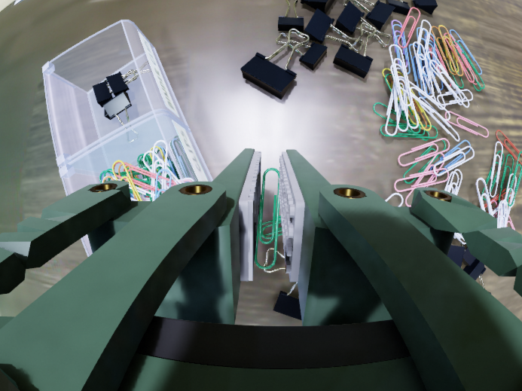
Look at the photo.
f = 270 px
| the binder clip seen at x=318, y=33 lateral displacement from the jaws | right: 3 centimeters |
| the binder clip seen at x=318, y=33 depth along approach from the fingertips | 8 centimeters |
